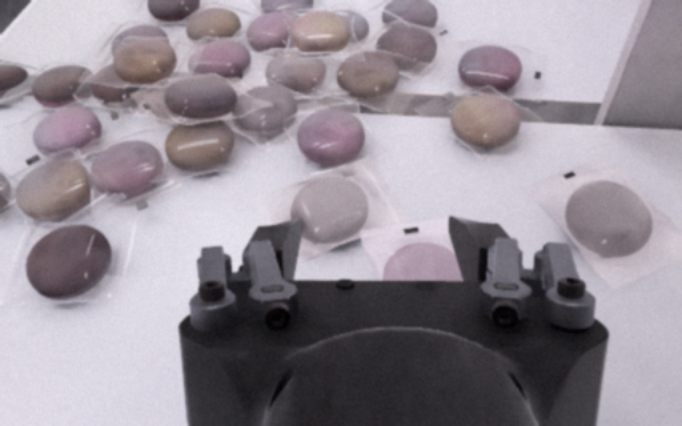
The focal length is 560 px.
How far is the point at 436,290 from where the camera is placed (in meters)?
0.14

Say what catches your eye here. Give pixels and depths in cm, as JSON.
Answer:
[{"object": "grey packaged disc", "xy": [601, 233], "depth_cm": 30.6}, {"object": "tan wrapped disc", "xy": [56, 189], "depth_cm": 34.5}]

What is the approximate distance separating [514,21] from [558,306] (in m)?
0.41

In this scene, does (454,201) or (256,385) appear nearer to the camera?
(256,385)

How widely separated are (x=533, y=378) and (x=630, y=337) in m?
0.22

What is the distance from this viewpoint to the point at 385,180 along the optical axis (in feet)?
1.20

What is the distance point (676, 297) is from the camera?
11.88 inches

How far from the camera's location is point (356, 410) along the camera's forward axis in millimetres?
74

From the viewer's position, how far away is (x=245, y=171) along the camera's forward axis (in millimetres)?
378

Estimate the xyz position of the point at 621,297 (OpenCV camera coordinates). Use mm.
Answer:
(151, 45, 303)

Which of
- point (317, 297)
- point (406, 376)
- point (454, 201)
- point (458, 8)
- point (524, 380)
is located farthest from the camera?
point (458, 8)

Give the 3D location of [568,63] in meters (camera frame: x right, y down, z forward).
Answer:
(0.173, -0.114, 0.430)

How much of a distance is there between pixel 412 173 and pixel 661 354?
17.3cm

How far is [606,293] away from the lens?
1.002 ft

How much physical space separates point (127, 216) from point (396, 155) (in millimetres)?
179

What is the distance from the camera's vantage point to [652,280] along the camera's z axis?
1.015ft

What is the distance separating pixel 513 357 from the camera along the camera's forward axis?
0.11 meters

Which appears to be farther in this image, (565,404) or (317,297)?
(317,297)
